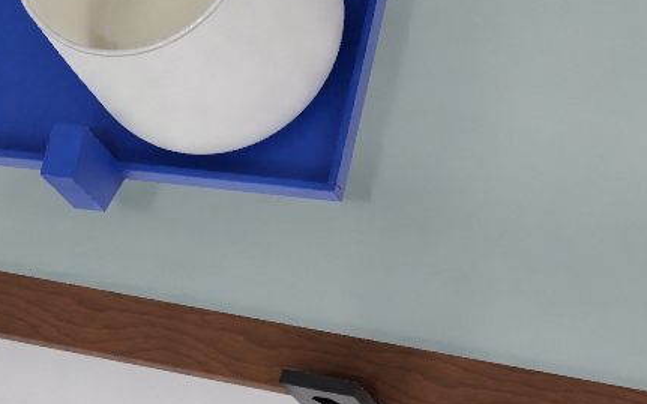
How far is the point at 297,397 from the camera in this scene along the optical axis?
0.898 m

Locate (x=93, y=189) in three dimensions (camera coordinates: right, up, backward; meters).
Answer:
(-0.078, 0.004, -0.939)

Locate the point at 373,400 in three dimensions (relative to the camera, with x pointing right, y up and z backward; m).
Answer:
(0.016, -0.064, -0.894)

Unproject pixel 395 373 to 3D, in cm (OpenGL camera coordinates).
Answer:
(2.4, -5.6, -91.0)

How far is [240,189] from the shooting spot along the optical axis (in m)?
0.948

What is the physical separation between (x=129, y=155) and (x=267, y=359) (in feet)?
0.303

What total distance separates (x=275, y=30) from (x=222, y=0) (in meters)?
0.036

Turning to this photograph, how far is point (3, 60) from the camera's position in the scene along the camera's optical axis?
99.1 cm

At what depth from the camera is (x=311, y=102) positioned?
95.0cm

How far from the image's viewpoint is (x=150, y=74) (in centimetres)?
88.6

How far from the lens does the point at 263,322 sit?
0.930 meters

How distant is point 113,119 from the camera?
97.0 cm

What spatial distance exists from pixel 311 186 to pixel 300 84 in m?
0.034

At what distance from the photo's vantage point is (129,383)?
1.003 m

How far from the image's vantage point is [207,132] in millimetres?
930
